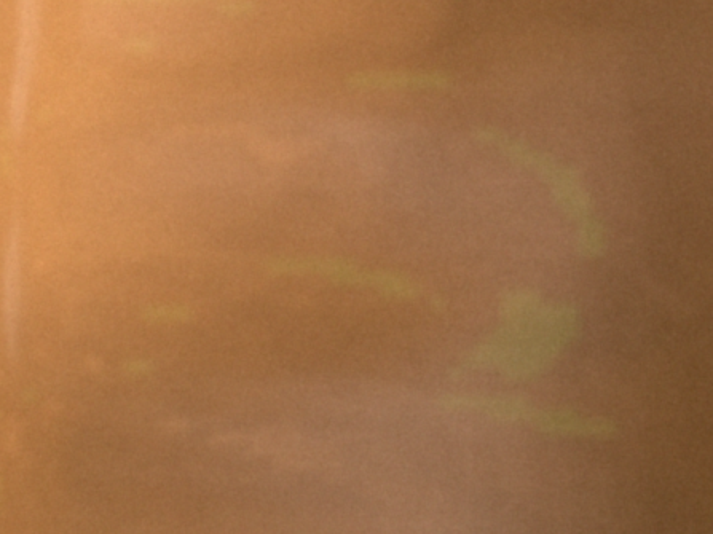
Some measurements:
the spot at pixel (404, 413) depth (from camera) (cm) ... 5.1
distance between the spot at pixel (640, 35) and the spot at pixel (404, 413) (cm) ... 1.7
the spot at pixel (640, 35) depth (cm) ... 4.9
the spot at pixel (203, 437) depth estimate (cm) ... 5.2
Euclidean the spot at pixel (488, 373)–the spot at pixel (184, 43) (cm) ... 1.8
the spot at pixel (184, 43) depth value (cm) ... 5.3
